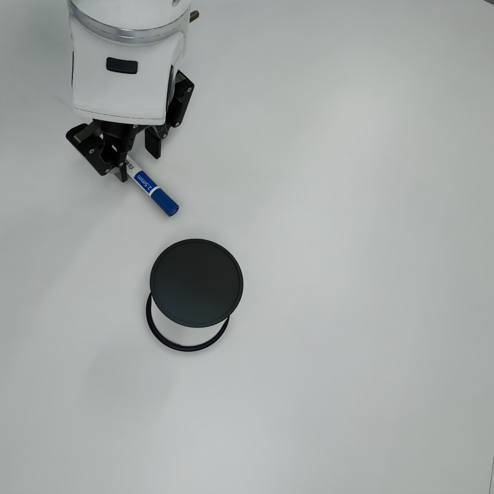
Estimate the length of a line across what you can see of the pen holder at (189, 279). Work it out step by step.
Actual size ≈ 7.9 cm
Edges: (150, 274), (230, 314)
Size in the image = √((230 - 150)² + (314 - 274)²) = 89 px
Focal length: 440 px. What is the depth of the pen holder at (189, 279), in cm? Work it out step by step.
Depth = focal length × actual size / size in the image = 440 × 7.9 / 89 = 39.1 cm
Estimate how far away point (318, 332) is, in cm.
50.5
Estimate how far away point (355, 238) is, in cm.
56.5
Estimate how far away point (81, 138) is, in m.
0.400
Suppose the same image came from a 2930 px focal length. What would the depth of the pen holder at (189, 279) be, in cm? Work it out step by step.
Depth = focal length × actual size / size in the image = 2930 × 7.9 / 89 = 260.1 cm
